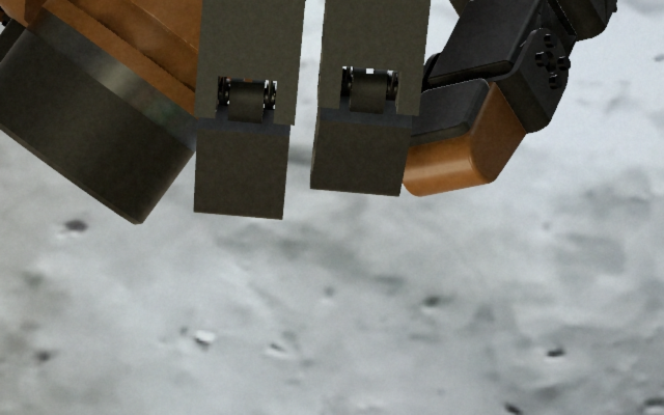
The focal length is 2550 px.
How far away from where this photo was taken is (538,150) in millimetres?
2020

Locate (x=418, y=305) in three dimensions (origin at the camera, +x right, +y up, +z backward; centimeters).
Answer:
(6.6, -7.4, -193.1)

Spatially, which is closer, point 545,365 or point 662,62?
point 545,365

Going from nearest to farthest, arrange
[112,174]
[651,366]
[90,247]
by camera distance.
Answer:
[112,174], [651,366], [90,247]

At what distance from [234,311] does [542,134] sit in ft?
0.954

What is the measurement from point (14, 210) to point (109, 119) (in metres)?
1.147

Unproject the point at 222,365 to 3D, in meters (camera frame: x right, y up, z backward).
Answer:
(-0.082, -0.119, -1.914)

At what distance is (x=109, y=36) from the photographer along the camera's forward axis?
35.77 inches

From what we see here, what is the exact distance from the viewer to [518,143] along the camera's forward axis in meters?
0.691

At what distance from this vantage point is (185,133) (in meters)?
0.926

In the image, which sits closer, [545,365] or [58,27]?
[58,27]

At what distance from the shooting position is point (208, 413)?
6.190 feet

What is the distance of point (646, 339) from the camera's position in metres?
1.888

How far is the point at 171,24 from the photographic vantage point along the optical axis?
905mm

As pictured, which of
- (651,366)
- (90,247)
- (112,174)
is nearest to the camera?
(112,174)

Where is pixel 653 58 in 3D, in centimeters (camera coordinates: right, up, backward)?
(26.1, 12.1, -207.4)

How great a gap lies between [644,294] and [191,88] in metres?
1.041

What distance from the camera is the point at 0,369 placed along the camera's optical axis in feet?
6.351

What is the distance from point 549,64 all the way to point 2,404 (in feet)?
4.136

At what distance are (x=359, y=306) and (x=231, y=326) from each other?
0.098 meters

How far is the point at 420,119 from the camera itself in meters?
0.686

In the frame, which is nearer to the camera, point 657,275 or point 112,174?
point 112,174

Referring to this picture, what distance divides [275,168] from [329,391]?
1.260 metres
